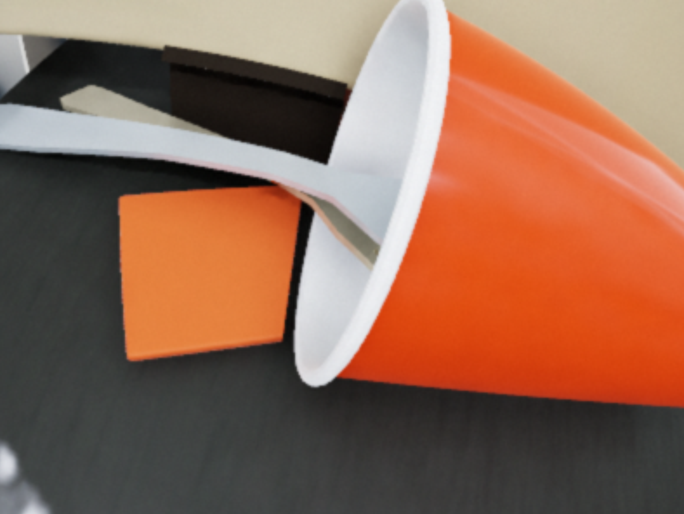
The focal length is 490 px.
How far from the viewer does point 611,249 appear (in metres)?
0.066

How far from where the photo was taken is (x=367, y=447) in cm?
9.9

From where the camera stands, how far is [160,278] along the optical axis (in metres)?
0.111

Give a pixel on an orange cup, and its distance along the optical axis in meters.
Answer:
(672, 294), 0.072 meters

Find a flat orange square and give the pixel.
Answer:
(238,250)

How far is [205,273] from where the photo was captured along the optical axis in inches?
4.49

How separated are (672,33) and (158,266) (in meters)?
0.152

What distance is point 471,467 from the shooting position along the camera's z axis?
0.100 metres

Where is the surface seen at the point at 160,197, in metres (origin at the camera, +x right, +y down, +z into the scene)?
(-0.048, -0.017, 0.126)

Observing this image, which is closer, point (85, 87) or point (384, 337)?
point (384, 337)

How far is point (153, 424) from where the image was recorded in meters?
0.092

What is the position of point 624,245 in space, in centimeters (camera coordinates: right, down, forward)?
(4.3, -0.3, 6.7)

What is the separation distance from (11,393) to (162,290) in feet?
0.140

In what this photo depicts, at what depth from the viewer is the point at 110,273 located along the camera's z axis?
11.2cm

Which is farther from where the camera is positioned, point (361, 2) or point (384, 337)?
point (361, 2)

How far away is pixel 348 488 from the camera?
0.093 metres

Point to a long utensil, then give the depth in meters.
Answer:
(375, 193), 0.113 meters

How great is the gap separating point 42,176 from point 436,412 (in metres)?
0.128

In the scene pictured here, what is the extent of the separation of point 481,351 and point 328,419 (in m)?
0.044
